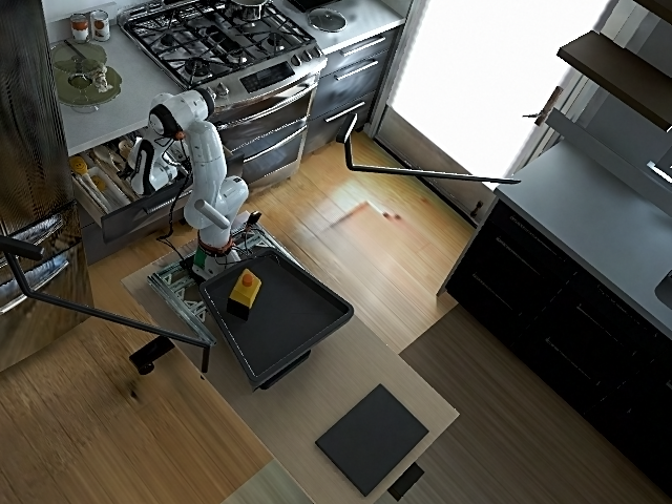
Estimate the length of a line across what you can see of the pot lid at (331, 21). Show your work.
Actual span ≈ 21.7 cm
Endpoints: (307, 15), (347, 25)
Apparent span = √((347 − 307)² + (25 − 15)²) = 41 px
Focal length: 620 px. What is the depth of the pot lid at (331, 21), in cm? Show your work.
Distance from the camera = focal length × actual span / apparent span = 620 × 21.7 / 41 = 328.1 cm
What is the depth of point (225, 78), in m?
2.846
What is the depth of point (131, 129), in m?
2.612
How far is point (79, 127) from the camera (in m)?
2.521
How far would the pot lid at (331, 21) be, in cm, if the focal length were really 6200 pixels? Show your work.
Distance from the camera = focal length × actual span / apparent span = 6200 × 21.7 / 41 = 3281.5 cm
